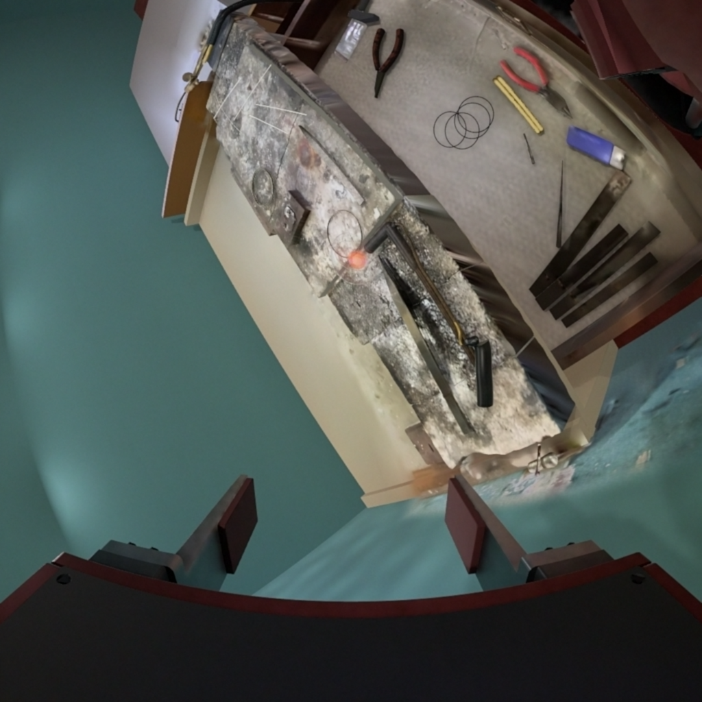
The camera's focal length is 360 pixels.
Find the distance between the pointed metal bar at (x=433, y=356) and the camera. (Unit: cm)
From where the picture was taken, the pointed metal bar at (x=433, y=356) is about 41.0cm away.
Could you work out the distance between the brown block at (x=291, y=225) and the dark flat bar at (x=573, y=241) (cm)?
As the crow flies, the brown block at (x=291, y=225) to the dark flat bar at (x=573, y=241) is 39.6cm.
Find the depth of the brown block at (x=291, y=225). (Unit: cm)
Looking through the camera, the brown block at (x=291, y=225) is about 48.8cm away.
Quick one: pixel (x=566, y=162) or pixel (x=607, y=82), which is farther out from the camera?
In this photo, of pixel (x=607, y=82) and pixel (x=566, y=162), the more distant one is pixel (x=566, y=162).
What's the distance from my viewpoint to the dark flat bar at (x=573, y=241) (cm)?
Measured from the camera, the dark flat bar at (x=573, y=241) is 41.8cm away.
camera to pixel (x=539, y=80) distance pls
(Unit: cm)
The estimated depth of pixel (x=539, y=80) from the camera is 36.1cm.
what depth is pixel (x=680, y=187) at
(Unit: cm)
In this image, the depth of pixel (x=680, y=187) is roughly 28.8cm.
